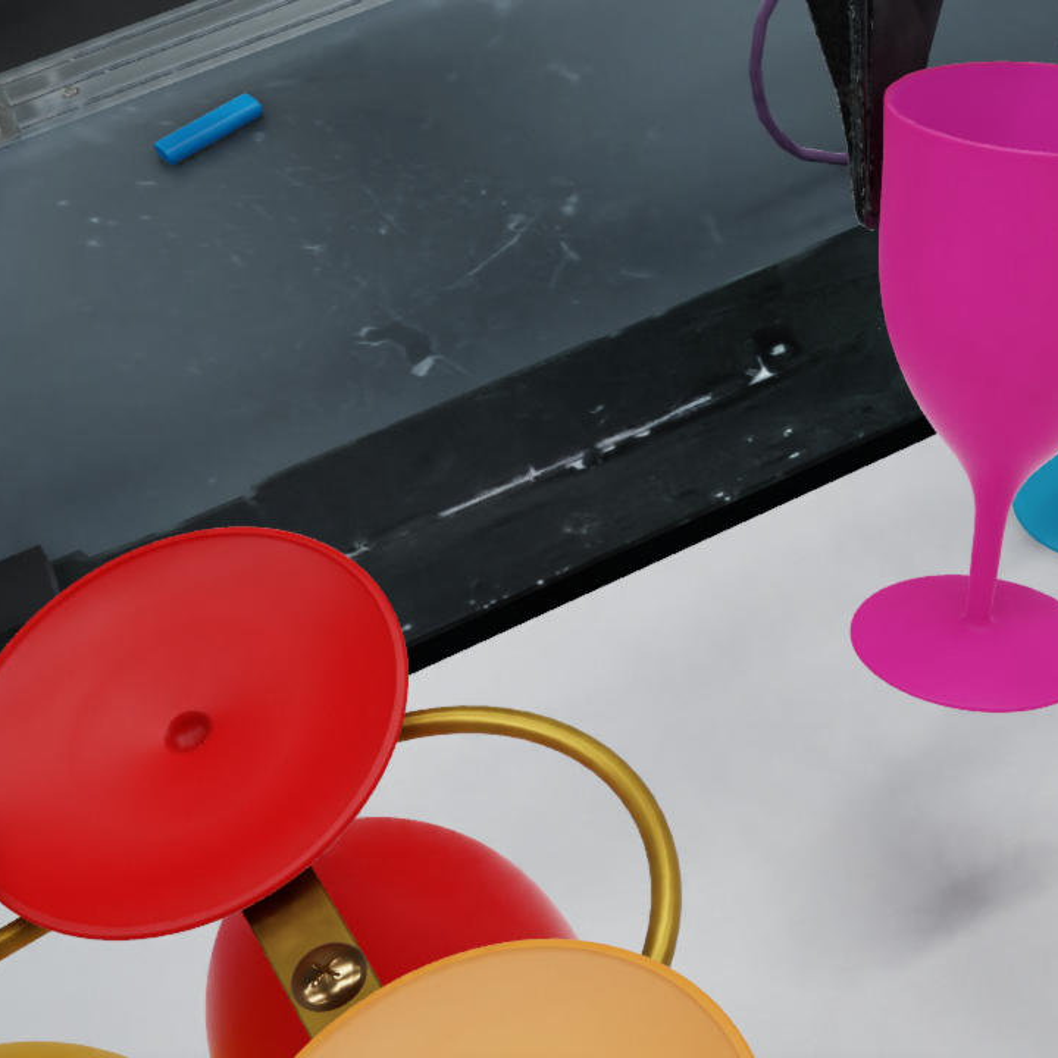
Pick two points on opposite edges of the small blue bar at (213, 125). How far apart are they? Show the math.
Real span ≈ 6.4 cm
Endpoints: (160, 155), (258, 101)
Span in pixels = √((258 - 160)² + (155 - 101)²) = 112 px
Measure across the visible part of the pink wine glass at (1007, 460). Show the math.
Real span ≈ 18.3 cm
Endpoints: (991, 712), (1033, 61)
Span in pixels = √((1033 - 991)² + (712 - 61)²) = 652 px
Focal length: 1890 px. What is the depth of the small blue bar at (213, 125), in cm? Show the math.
Distance = focal length · real span / span in pixels = 1890 · 6.4 / 112 = 108.0 cm
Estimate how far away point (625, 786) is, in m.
0.28
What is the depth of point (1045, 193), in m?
0.46
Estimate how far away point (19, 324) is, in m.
0.97
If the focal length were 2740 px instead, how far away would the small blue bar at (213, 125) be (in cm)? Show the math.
Distance = focal length · real span / span in pixels = 2740 · 6.4 / 112 = 156.6 cm
